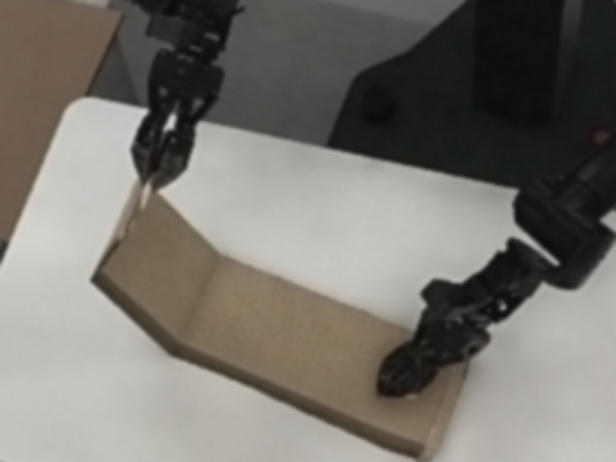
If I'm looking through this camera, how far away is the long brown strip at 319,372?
7.7 feet
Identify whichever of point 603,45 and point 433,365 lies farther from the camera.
Point 603,45
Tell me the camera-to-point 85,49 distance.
9.9 feet
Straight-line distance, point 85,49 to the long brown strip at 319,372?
3.1 feet
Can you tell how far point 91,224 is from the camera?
8.1 feet
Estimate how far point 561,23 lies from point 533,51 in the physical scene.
0.3 feet
